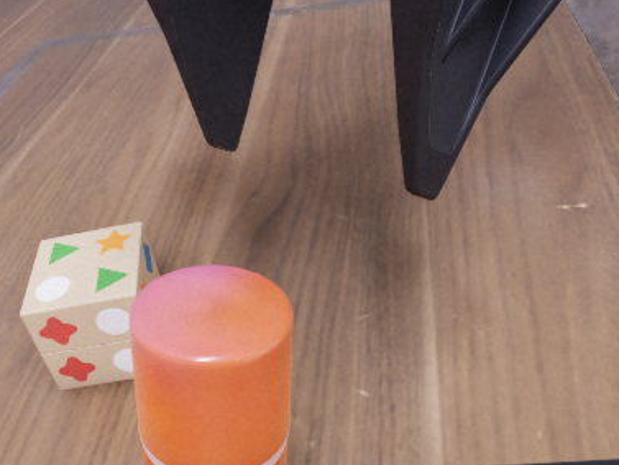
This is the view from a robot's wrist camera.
Prompt: Could you estimate how far the orange glue stick cap located at x=219, y=372 is from the camera?
A) 3.7 inches
B) 2.3 inches
Response: A

Prompt: The point at x=184, y=50 vs the point at x=99, y=101, which is nearer the lens?
A) the point at x=99, y=101
B) the point at x=184, y=50
Response: B

Prompt: Hey, which is nearer the camera, the point at x=133, y=58 or the point at x=298, y=173?
A) the point at x=133, y=58
B) the point at x=298, y=173
Response: B

Prompt: does the point at x=142, y=193 exceed 40 inches in distance from the camera
A) No
B) Yes
Response: A

Prompt: If I'm looking through this camera, how far away is the point at x=598, y=102?
A) 15.9 inches
B) 26.1 inches
Response: A

